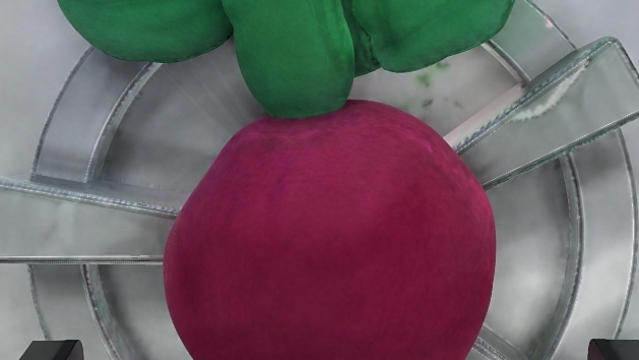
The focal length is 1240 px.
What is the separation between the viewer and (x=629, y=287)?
0.865ft

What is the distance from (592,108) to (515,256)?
4.2 cm

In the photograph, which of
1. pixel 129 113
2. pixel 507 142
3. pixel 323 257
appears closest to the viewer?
pixel 323 257

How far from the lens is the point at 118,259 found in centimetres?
25.1

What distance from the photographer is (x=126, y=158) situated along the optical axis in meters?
0.269

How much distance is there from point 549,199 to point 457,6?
2.62 inches

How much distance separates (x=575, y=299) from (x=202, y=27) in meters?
0.100

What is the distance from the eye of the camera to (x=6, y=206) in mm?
250

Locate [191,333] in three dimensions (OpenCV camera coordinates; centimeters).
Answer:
(-2.3, 2.7, 22.1)

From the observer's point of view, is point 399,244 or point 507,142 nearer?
point 399,244

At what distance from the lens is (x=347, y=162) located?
0.212m

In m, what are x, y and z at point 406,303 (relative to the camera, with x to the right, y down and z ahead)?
(0.015, 0.021, 0.208)

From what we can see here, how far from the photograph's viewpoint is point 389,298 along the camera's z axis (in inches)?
8.15

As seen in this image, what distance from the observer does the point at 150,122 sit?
268 millimetres

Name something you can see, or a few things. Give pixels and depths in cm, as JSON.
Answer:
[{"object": "pink toy radish", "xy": [337, 295], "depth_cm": 20.5}]

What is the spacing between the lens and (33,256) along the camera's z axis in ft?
0.823

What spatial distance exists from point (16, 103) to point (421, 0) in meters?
0.101

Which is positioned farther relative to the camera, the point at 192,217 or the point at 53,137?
the point at 53,137
